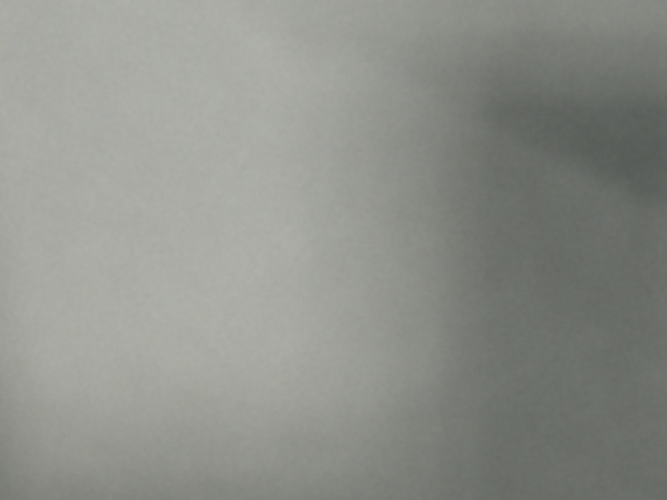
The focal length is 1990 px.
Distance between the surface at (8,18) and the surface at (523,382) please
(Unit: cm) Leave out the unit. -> 4.7
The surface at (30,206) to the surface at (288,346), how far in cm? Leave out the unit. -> 2.2
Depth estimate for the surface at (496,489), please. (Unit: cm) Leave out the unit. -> 15.3
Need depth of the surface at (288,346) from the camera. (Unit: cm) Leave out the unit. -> 15.2
